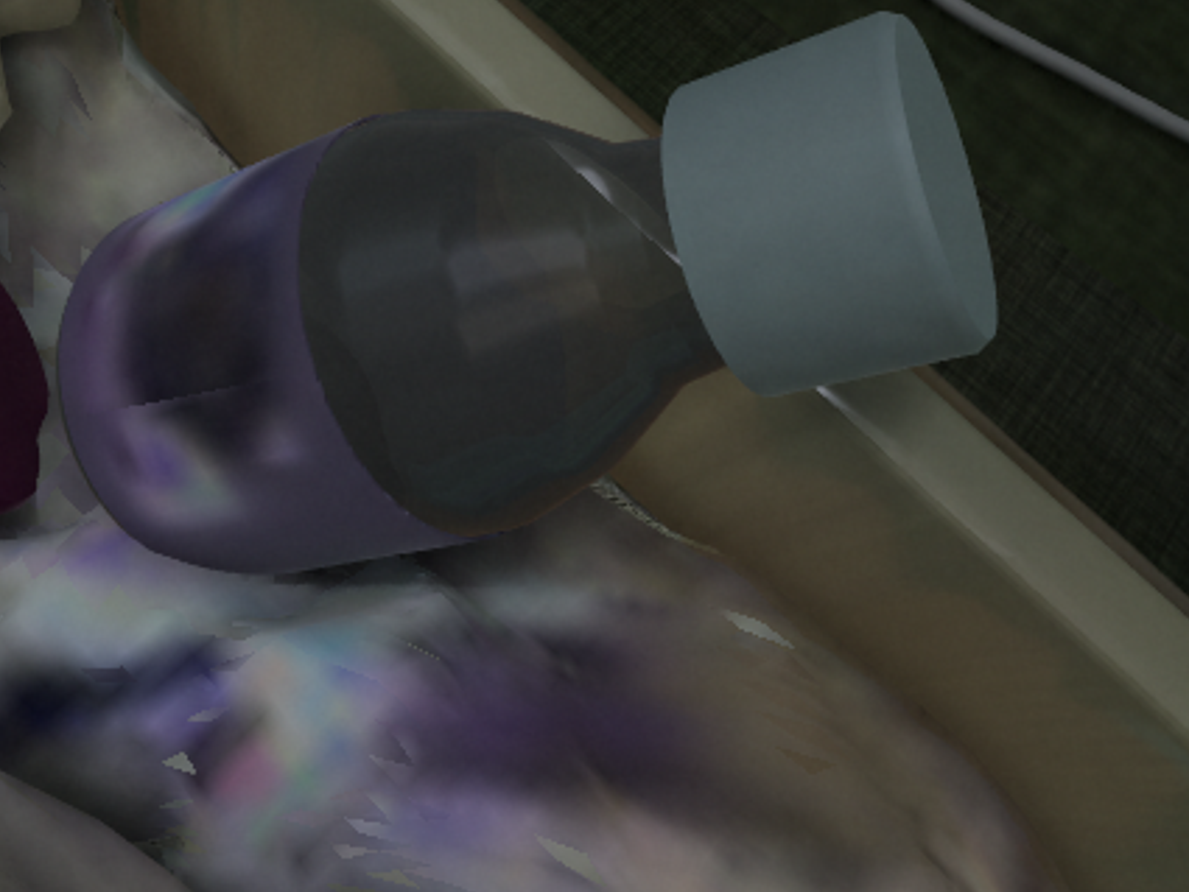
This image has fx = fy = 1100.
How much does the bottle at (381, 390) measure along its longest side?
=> 3.9 in.
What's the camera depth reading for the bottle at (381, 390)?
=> 4.2 in.
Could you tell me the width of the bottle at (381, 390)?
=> 1.7 in.
